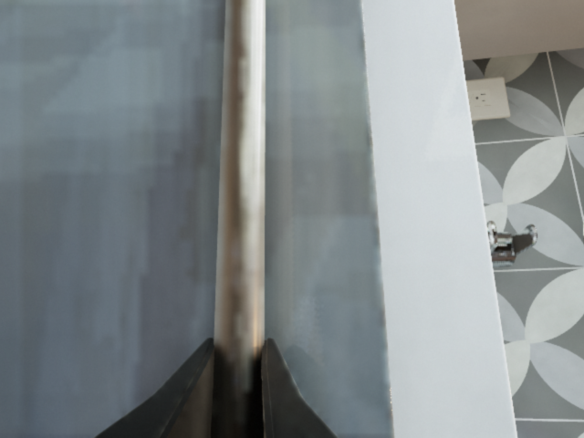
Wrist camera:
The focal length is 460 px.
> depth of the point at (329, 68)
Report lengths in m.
0.162 meters.
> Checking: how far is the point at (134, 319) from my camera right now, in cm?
14.5 centimeters.
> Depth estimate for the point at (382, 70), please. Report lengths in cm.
32.6 centimeters.
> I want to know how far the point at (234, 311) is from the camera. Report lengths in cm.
10.7 centimeters.
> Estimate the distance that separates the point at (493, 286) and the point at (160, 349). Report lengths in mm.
207 millimeters.
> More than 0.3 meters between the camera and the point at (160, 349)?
No.
